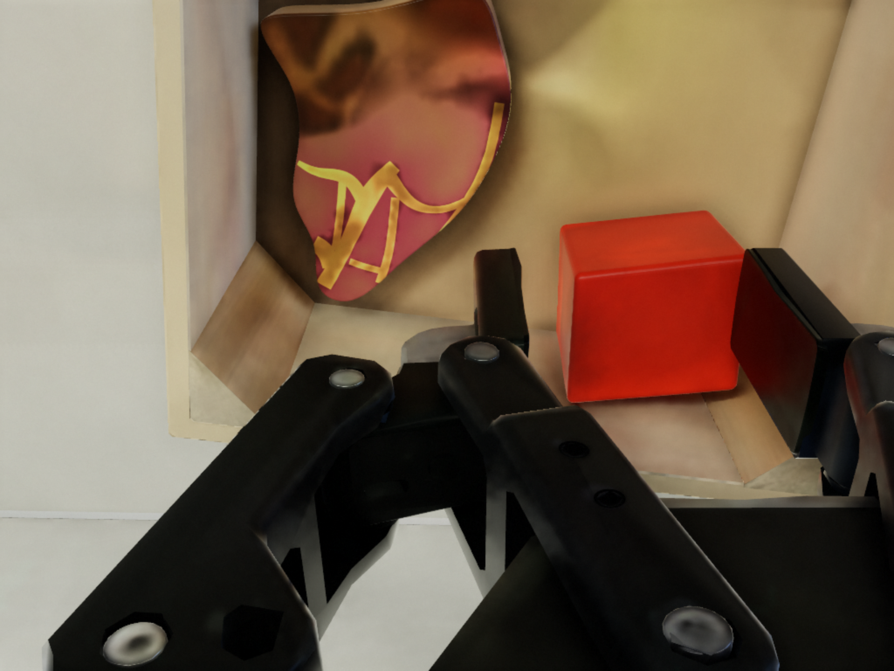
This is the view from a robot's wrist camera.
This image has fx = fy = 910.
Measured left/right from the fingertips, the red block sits 1.3 cm right.
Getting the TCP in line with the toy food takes 3.8 cm left and 3.2 cm up.
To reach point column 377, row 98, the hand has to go left.
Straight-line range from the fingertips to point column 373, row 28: 7.3 cm.
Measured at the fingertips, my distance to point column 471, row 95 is 5.2 cm.
